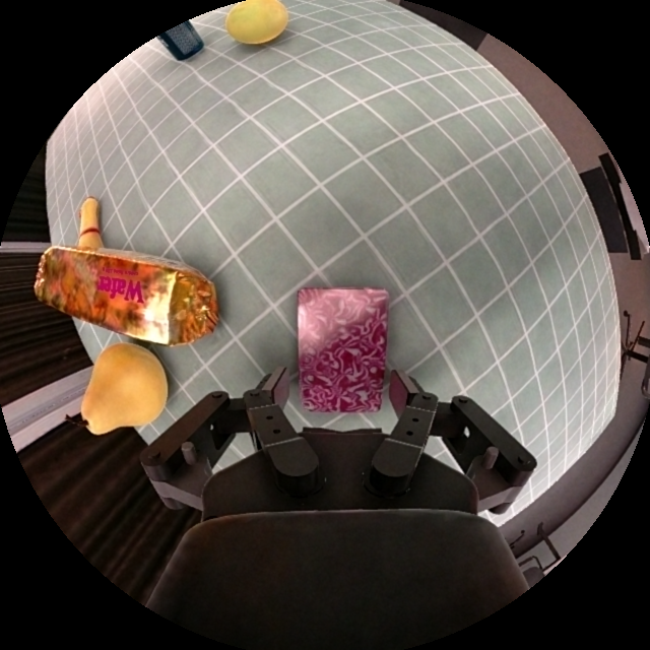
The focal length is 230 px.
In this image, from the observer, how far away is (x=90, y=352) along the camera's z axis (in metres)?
0.167

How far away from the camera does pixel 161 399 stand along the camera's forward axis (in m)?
0.145

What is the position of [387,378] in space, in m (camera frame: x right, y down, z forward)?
(0.045, 0.038, 0.158)

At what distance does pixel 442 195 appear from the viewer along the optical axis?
13.1 cm

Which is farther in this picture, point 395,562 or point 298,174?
point 298,174

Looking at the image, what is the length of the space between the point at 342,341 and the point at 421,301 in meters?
0.061

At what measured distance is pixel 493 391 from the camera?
155mm

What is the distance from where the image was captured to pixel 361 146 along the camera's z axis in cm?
12.9

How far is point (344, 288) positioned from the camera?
14.2 cm

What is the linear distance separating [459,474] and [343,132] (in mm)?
204

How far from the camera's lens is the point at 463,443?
3.48 inches

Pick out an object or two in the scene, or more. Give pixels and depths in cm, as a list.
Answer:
- yellow pear (135, 393): 12.0 cm
- golden snack package (161, 306): 11.3 cm
- pink playing card (346, 336): 14.6 cm
- yellow rubber chicken toy (91, 217): 12.9 cm

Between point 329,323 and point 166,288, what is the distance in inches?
4.07

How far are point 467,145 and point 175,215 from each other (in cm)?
24.3

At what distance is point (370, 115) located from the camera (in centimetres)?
12.3

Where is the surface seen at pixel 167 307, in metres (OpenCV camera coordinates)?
(-0.093, -0.010, 0.114)

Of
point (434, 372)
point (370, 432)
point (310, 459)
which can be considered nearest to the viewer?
point (310, 459)

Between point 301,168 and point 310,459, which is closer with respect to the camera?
point 310,459
